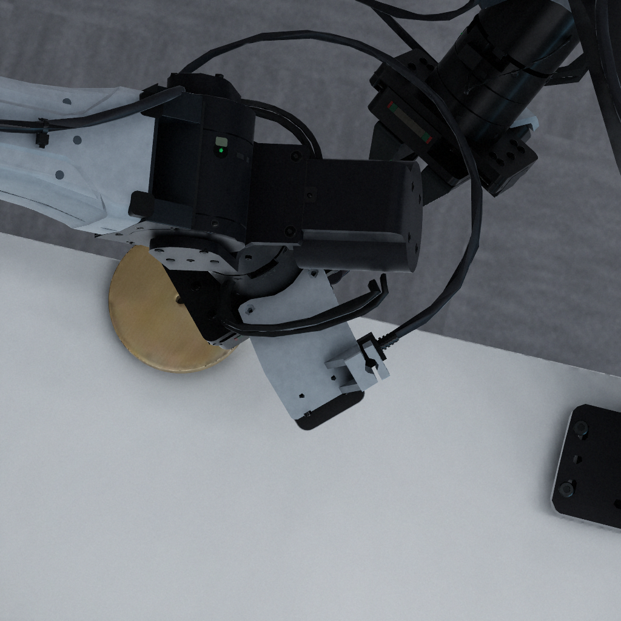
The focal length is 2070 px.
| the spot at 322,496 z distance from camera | 1.29 m |
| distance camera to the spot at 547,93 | 2.08 m |
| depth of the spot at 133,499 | 1.29 m |
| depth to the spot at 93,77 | 2.08 m |
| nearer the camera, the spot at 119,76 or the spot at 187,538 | the spot at 187,538 |
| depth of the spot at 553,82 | 1.24 m |
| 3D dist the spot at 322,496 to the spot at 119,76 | 0.89 m |
